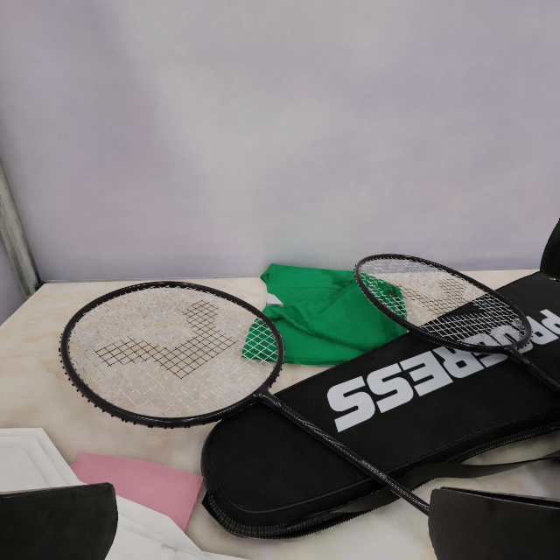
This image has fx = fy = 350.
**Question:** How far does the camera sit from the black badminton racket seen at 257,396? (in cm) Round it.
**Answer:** That's 30 cm.

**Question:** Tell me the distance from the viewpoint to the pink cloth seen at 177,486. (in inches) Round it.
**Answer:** 10 in or so.

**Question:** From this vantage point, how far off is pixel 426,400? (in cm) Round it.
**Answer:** 32 cm or so.

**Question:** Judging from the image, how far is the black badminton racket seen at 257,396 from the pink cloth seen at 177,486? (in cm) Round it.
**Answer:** Just about 9 cm.

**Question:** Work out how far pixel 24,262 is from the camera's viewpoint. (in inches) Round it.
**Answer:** Somewhere near 22 in.

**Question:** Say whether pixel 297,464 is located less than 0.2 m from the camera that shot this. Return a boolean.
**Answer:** False

